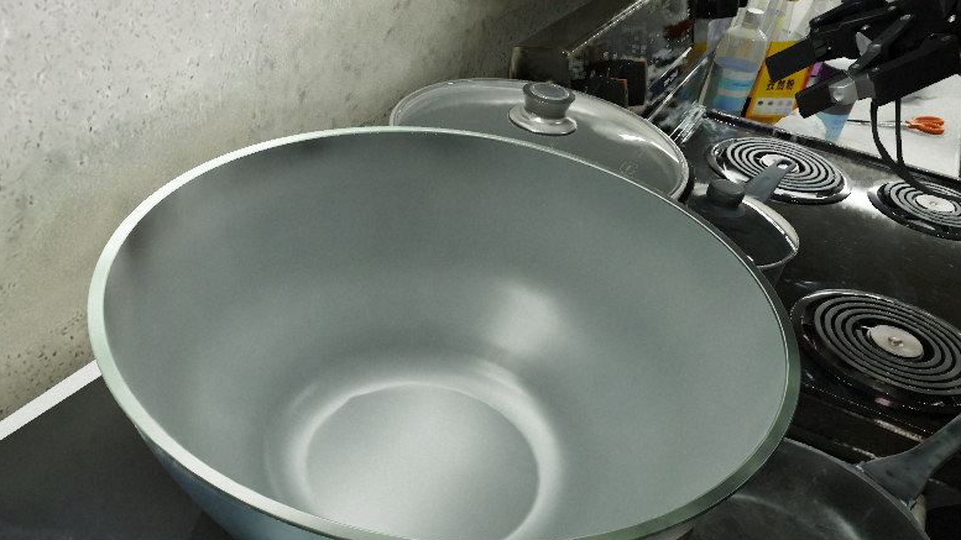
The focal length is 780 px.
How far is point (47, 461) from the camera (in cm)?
40.3
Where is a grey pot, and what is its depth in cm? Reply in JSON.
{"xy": [767, 176], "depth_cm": 102.8}
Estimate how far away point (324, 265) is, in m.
0.458
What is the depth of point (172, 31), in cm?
47.2
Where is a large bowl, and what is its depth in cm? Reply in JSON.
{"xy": [259, 305], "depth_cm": 43.3}
